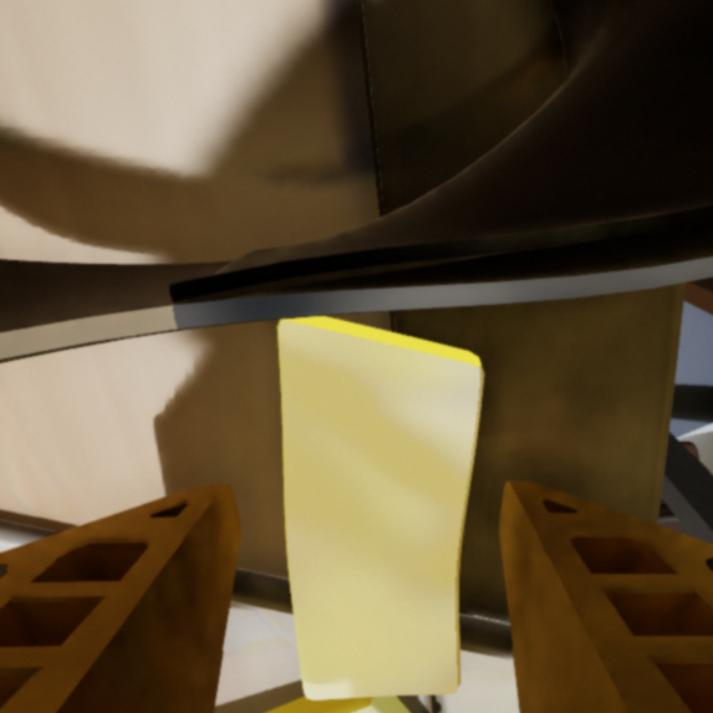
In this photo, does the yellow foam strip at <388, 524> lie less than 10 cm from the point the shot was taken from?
Yes
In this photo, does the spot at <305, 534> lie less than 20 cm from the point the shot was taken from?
Yes
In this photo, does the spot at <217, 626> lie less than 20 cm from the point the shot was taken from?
Yes
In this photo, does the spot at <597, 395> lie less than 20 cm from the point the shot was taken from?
Yes
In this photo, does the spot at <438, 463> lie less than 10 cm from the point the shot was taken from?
Yes
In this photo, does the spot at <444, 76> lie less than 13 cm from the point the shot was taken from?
Yes
